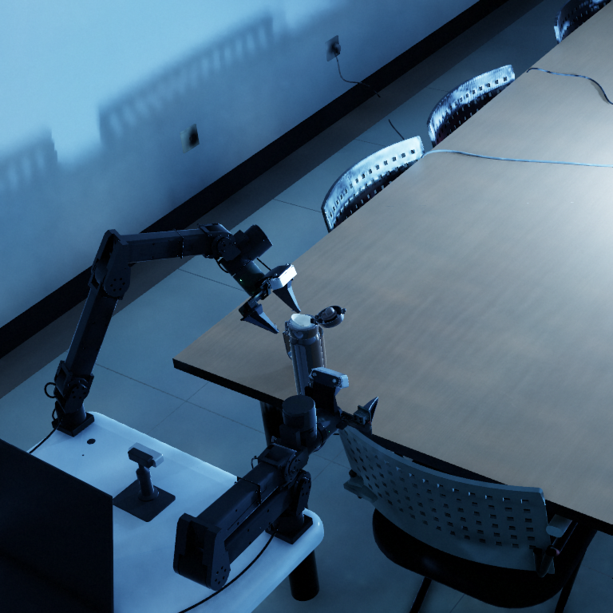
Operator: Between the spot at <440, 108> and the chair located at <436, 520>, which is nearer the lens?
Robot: The chair located at <436, 520>
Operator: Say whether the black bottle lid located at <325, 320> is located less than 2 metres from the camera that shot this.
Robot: No
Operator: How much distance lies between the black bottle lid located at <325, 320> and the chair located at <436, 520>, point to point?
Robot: 0.47 metres
